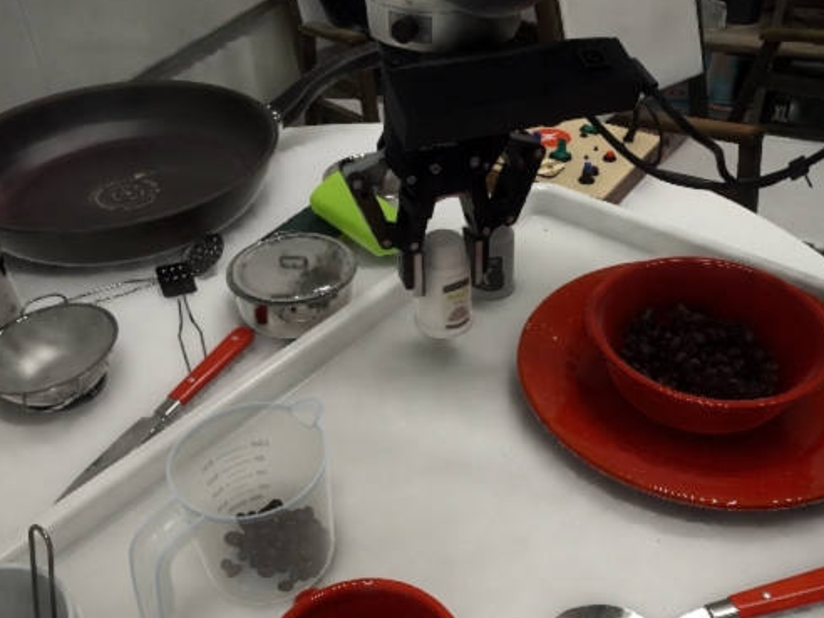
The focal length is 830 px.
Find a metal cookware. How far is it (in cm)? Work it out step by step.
Position in the image: (290, 268)
Edges: (233, 267), (353, 267)
Size in the image = 353 − 233 = 120 px
Real size ≈ 9.6 cm
Distance = focal length × real size / size in the image = 830 × 9.6 / 120 = 66.4 cm
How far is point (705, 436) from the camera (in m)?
0.556
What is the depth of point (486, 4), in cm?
33.1
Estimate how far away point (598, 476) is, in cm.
53.4
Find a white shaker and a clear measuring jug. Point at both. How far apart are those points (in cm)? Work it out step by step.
White shaker: pixel (439, 300), depth ≈ 58.0 cm
Clear measuring jug: pixel (275, 541), depth ≈ 42.2 cm
Difference in the image plane ≈ 15.5 cm
Depth difference = 58.0 − 42.2 = 15.8 cm
Total distance = √(difference in the image plane² + depth difference²) = √(15.5² + 15.8²) = 22.1 cm
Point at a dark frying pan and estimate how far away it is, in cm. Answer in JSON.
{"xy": [94, 198], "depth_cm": 81.7}
